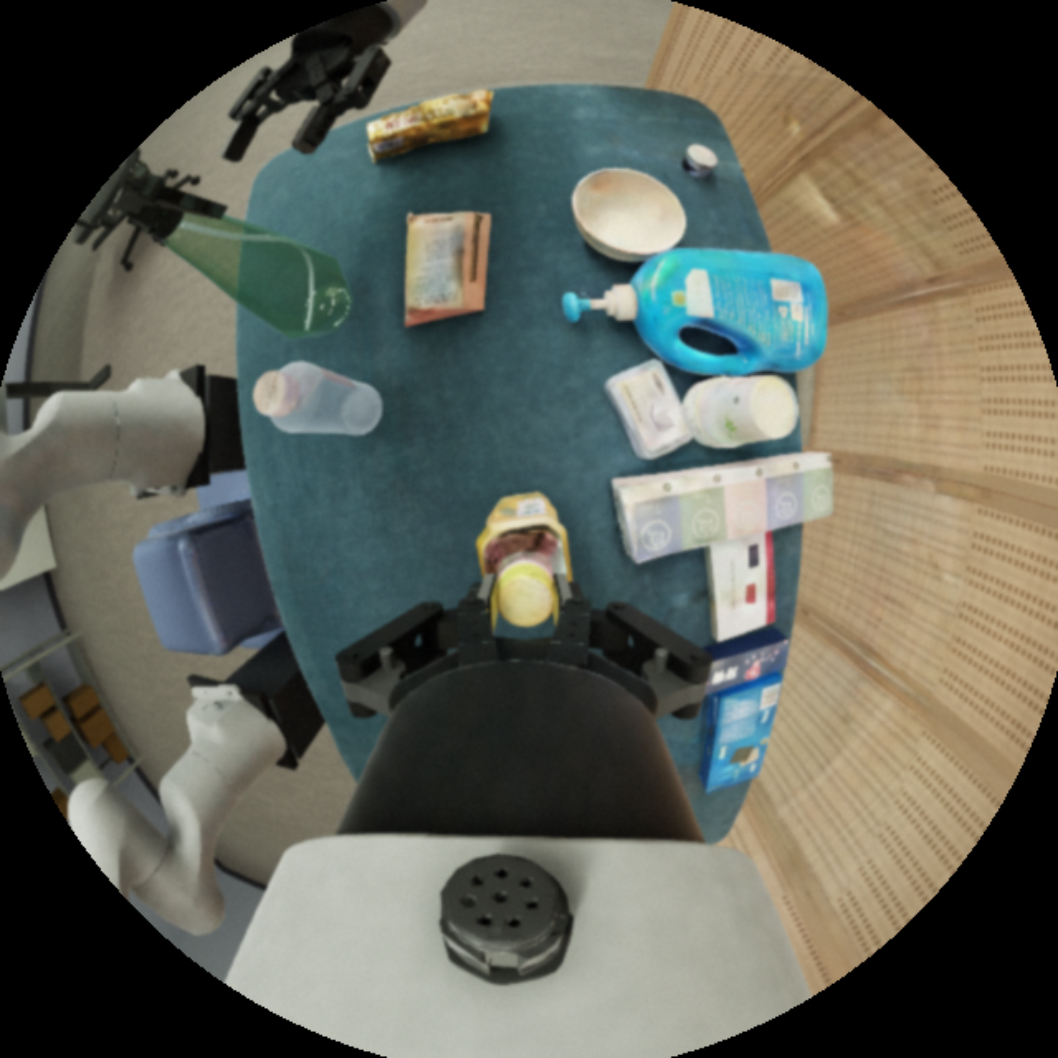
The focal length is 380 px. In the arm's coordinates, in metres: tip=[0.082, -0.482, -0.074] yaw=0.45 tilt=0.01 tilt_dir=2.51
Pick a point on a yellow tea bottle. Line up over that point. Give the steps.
Yellow tea bottle: pixel (521, 539)
Spot straight below the gripper: (526, 578)
Error right in the picture ≈ -0.003 m
Error up in the picture ≈ 0.022 m
Picture right, in the arm's axes = (cos(yaw), sin(yaw)) = (cos(0.45), sin(0.45)) = (0.900, 0.435)
Picture up, in the arm's axes = (-sin(yaw), cos(yaw)) = (-0.435, 0.900)
Move = error right × picture right + error up × picture up = -0.003 × (0.900, 0.435) + 0.022 × (-0.435, 0.900) = (-0.012, 0.018) m
Goal = tip + move = (0.082, -0.482) + (-0.012, 0.018) = (0.070, -0.464) m
Distance to move = √((-0.012)² + 0.018²) = 0.022 m
Lined up already (within 0.02 m)? 0.022 ≥ 0.02, so no
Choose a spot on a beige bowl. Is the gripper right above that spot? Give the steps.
Beige bowl: pixel (632, 233)
Spot straight below the gripper: (526, 578)
Error right in the picture ≈ 0.115 m
Error up in the picture ≈ 0.331 m
Picture right, in the arm's axes = (cos(yaw), sin(yaw)) = (cos(0.45), sin(0.45)) = (0.900, 0.435)
Picture up, in the arm's axes = (-sin(yaw), cos(yaw)) = (-0.435, 0.900)
Move = error right × picture right + error up × picture up = 0.115 × (0.900, 0.435) + 0.331 × (-0.435, 0.900) = (-0.040, 0.348) m
Goal = tip + move = (0.082, -0.482) + (-0.040, 0.348) = (0.042, -0.134) m
Distance to move = √((-0.040)² + 0.348²) = 0.350 m
Lined up (within 0.02 m)? 0.350 ≥ 0.02, so no
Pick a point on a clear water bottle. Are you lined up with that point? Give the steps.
Clear water bottle: pixel (357, 412)
Spot straight below the gripper: (526, 578)
Error right in the picture ≈ -0.155 m
Error up in the picture ≈ 0.115 m
Picture right, in the arm's axes = (cos(yaw), sin(yaw)) = (cos(0.45), sin(0.45)) = (0.900, 0.435)
Picture up, in the arm's axes = (-sin(yaw), cos(yaw)) = (-0.435, 0.900)
Move = error right × picture right + error up × picture up = -0.155 × (0.900, 0.435) + 0.115 × (-0.435, 0.900) = (-0.190, 0.036) m
Goal = tip + move = (0.082, -0.482) + (-0.190, 0.036) = (-0.108, -0.446) m
Distance to move = √((-0.190)² + 0.036²) = 0.193 m
Lined up (within 0.02 m)? 0.193 ≥ 0.02, so no
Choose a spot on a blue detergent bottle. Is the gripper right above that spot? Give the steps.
Blue detergent bottle: pixel (776, 319)
Spot straight below the gripper: (526, 578)
Error right in the picture ≈ 0.247 m
Error up in the picture ≈ 0.223 m
Picture right, in the arm's axes = (cos(yaw), sin(yaw)) = (cos(0.45), sin(0.45)) = (0.900, 0.435)
Picture up, in the arm's axes = (-sin(yaw), cos(yaw)) = (-0.435, 0.900)
Move = error right × picture right + error up × picture up = 0.247 × (0.900, 0.435) + 0.223 × (-0.435, 0.900) = (0.125, 0.308) m
Goal = tip + move = (0.082, -0.482) + (0.125, 0.308) = (0.207, -0.174) m
Distance to move = √(0.125² + 0.308²) = 0.332 m
Lined up (within 0.02 m)? 0.332 ≥ 0.02, so no
